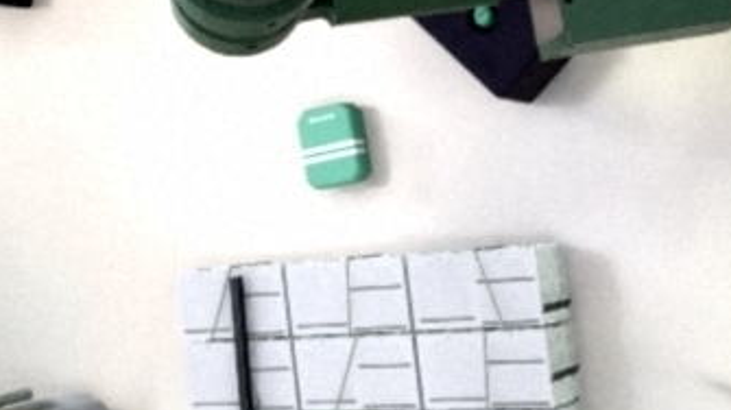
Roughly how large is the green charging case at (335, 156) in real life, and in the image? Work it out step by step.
True span ≈ 5.5 cm
Edge pixels: (326, 105), (341, 187)
Span in the image = sqrt((341 - 326)^2 + (187 - 105)^2) = 83 px
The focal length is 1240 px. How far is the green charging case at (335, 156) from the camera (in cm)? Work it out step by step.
Distance from the camera = focal length * true span / span in the image = 1240 * 5.5 / 83 = 82.2 cm
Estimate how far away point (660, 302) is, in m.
0.752
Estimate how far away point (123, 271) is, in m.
0.909
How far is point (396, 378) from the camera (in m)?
0.771
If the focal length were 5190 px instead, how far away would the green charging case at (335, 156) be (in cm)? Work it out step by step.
Distance from the camera = focal length * true span / span in the image = 5190 * 5.5 / 83 = 343.9 cm
